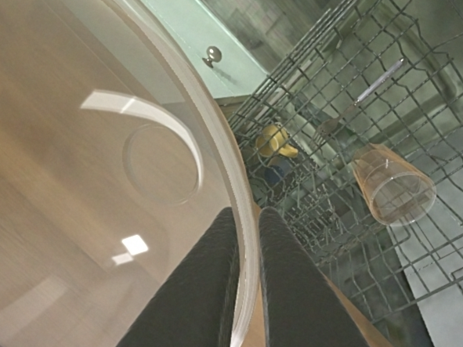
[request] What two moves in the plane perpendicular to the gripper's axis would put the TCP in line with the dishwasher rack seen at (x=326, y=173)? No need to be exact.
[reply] right: 12 cm and down: 10 cm
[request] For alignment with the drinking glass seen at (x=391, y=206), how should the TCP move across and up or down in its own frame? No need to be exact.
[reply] right: 20 cm and down: 12 cm
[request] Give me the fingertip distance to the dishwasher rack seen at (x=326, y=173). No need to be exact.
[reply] about 42 cm
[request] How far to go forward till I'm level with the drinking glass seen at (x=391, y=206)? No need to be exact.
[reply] about 28 cm
